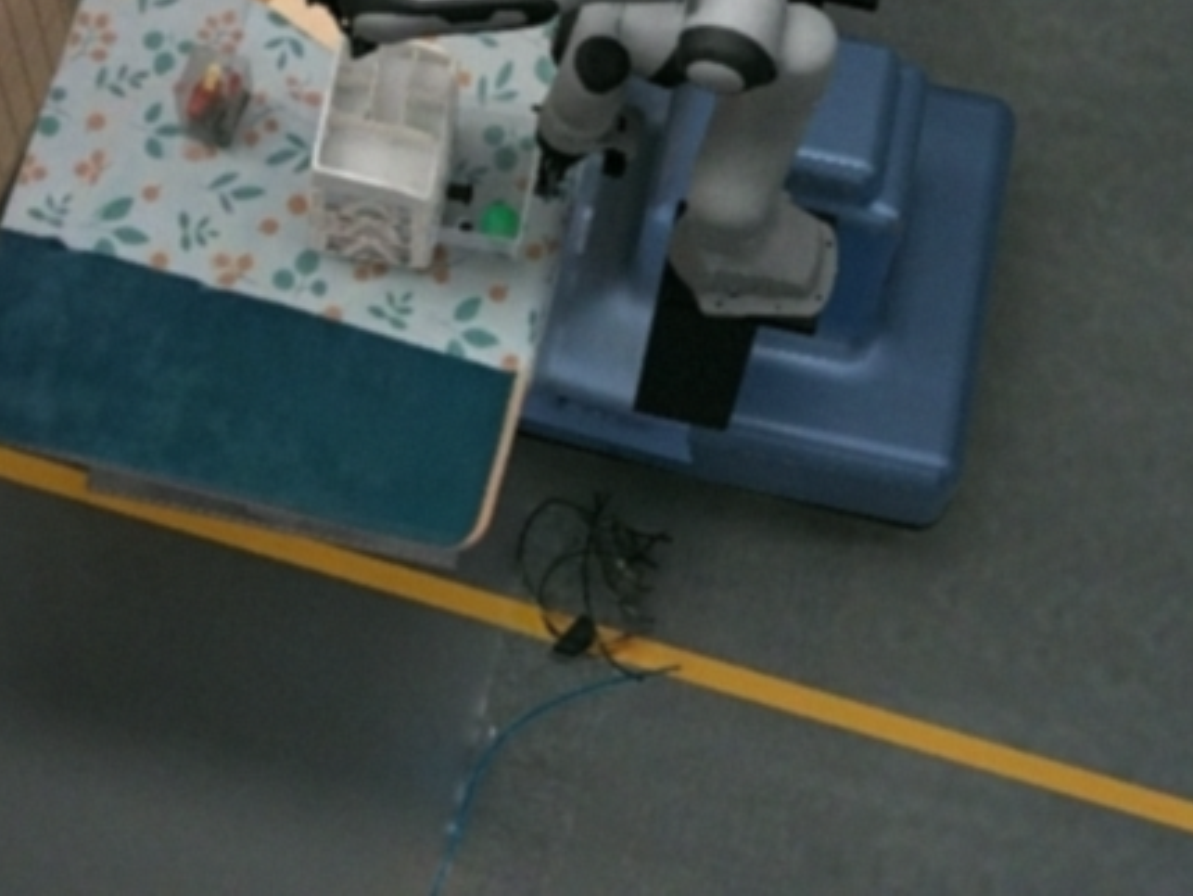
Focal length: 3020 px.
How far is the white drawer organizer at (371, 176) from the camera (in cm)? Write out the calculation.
Physical size ≈ 30.3 cm
Edge pixels: (403, 263), (446, 47)
Size in pixels = √((446 - 403)² + (263 - 47)²) = 220 px
Depth = focal length · physical size / size in pixels = 3020 · 30.3 / 220 = 415.9 cm
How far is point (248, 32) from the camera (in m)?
4.113
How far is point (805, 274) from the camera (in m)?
3.915
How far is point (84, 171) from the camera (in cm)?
400.8
